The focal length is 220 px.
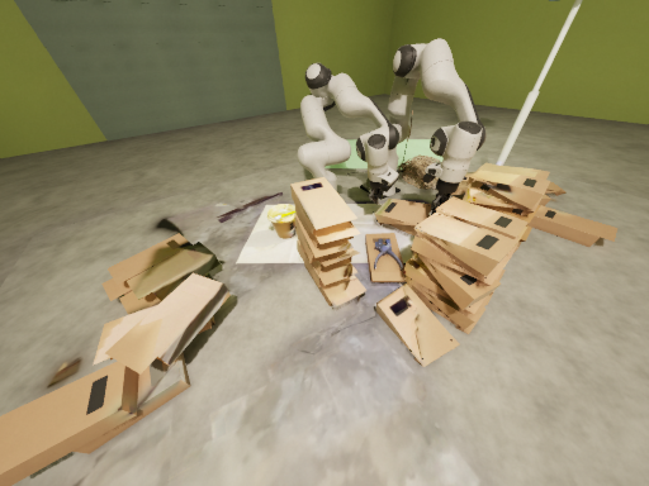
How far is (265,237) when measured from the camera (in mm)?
1105

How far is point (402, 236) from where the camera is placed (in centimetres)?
106.1

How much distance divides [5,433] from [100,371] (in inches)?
6.42

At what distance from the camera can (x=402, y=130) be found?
113.3 centimetres

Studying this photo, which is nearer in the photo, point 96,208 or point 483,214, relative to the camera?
point 483,214

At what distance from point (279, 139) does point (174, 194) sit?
51.88 inches

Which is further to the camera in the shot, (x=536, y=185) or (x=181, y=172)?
(x=181, y=172)

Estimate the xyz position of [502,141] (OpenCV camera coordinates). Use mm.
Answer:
(1672, -958, 2022)

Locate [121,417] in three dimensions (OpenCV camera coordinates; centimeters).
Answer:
(-46.7, 40.0, 49.4)

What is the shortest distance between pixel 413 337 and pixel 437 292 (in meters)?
0.16

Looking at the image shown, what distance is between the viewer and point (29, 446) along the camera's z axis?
0.44 m

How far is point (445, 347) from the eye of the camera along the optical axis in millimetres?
627

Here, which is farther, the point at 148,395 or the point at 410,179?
the point at 410,179

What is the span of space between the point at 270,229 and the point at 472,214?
890 millimetres

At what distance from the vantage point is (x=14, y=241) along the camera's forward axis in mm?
1186

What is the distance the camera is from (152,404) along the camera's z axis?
557 mm

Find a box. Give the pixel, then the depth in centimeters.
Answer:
[166, 279], 76.5 centimeters

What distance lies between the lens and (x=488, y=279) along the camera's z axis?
0.57m
